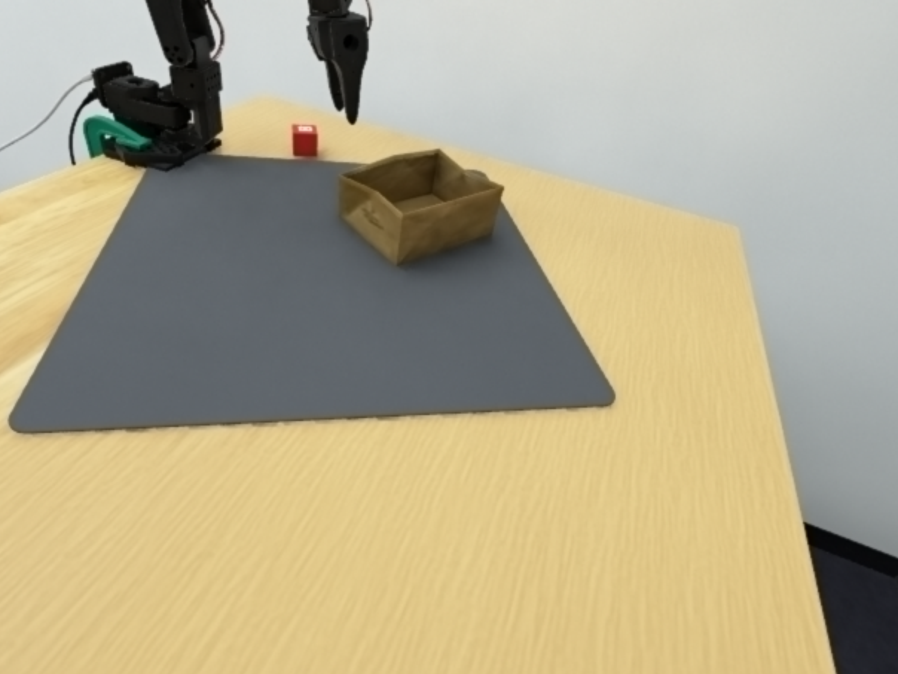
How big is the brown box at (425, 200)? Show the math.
Actual size ≈ 14.9 cm
Edges: (348, 226), (489, 180)
Apparent size = √((489 - 348)² + (226 - 180)²) = 148 px
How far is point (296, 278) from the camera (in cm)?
44.1
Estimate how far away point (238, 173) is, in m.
0.578
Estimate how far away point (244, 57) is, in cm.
101.8
